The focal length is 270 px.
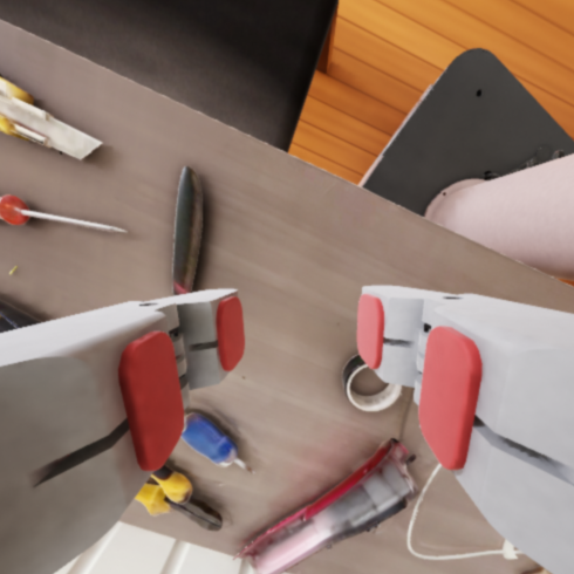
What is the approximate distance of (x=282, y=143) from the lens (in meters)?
0.487

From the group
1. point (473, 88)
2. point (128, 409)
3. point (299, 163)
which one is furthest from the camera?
point (473, 88)

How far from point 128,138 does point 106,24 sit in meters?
0.401

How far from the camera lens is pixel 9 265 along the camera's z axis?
0.764ft

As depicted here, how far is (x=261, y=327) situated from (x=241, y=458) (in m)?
0.141

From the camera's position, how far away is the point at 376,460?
0.655 ft

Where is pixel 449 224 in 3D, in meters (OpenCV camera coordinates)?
(0.328, -0.106, 0.564)

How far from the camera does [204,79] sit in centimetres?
48.0

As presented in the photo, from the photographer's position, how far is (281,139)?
484 mm

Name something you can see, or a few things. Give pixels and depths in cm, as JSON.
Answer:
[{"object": "blue cylinder", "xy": [203, 442], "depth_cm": 21.8}, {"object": "tape roll", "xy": [390, 395], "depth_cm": 20.7}]

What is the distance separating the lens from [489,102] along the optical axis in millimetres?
627

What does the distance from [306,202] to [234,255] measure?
0.212 ft

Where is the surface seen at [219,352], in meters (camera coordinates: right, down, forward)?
(-0.026, 0.029, 0.108)

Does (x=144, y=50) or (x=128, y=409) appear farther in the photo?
(x=144, y=50)

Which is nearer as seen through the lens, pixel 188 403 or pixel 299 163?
pixel 188 403

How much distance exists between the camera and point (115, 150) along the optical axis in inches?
8.42

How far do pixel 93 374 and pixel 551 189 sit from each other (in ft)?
1.538

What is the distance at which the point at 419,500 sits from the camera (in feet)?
0.720
